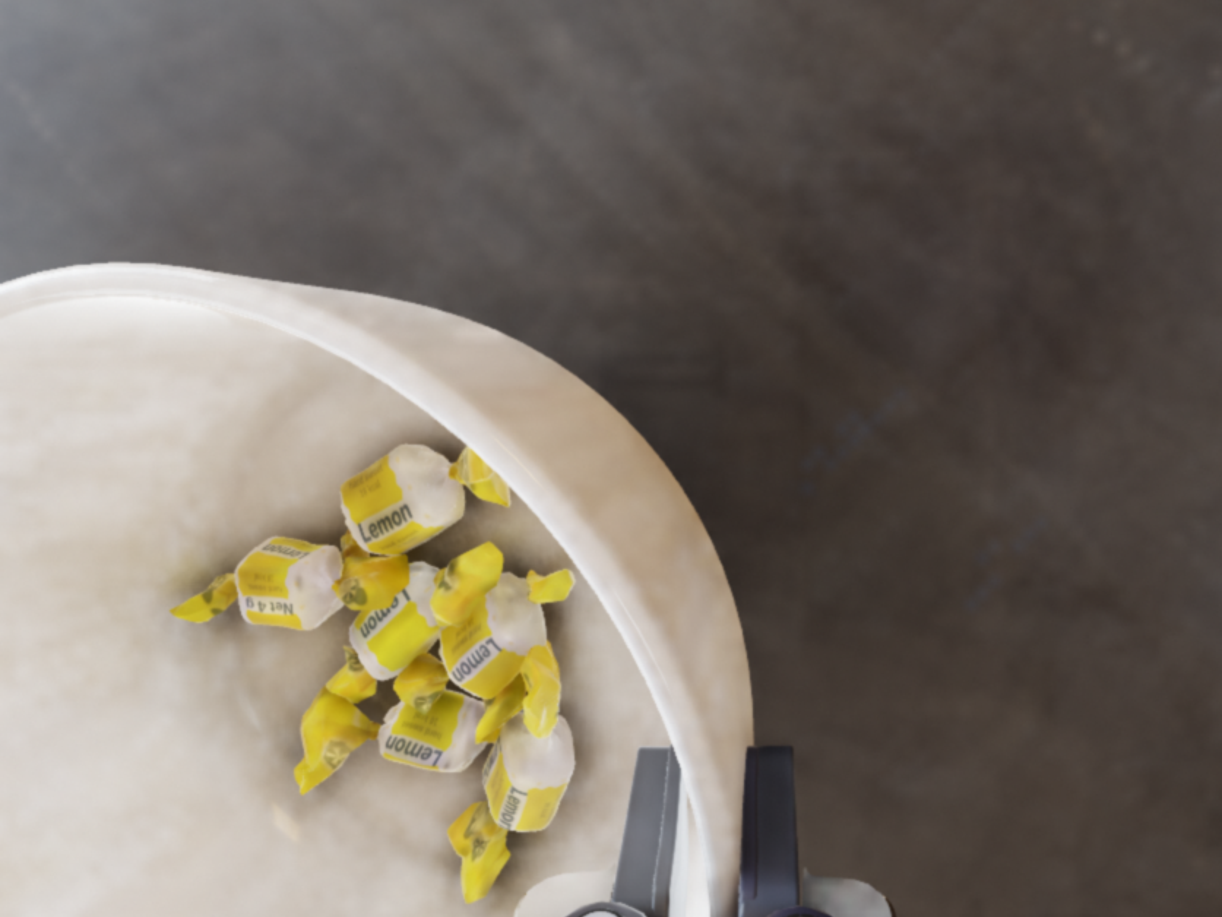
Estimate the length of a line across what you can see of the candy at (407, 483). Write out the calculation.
True size: about 1.8 cm
Endpoints: (392, 450), (431, 537)
Apparent size = sqrt((431 - 392)^2 + (537 - 450)^2) = 95 px
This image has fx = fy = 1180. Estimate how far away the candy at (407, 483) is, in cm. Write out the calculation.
Depth = focal length * true size / apparent size = 1180 * 1.8 / 95 = 22.4 cm
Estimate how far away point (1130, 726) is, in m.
0.240
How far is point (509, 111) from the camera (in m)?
0.255
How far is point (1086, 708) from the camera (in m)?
0.242
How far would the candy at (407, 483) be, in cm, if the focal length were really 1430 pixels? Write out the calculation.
Depth = focal length * true size / apparent size = 1430 * 1.8 / 95 = 27.1 cm
